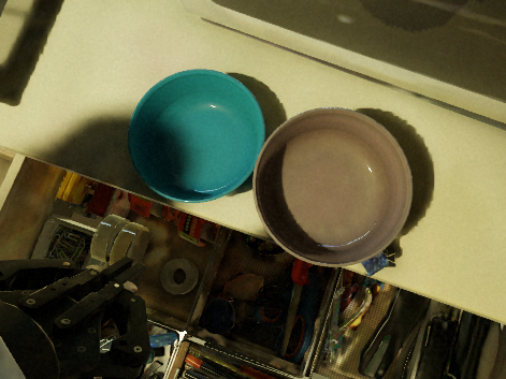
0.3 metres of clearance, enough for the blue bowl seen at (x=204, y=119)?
Yes
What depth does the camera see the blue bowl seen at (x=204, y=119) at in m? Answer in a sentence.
Seen from the camera, the blue bowl seen at (x=204, y=119) lies at a depth of 0.399 metres.
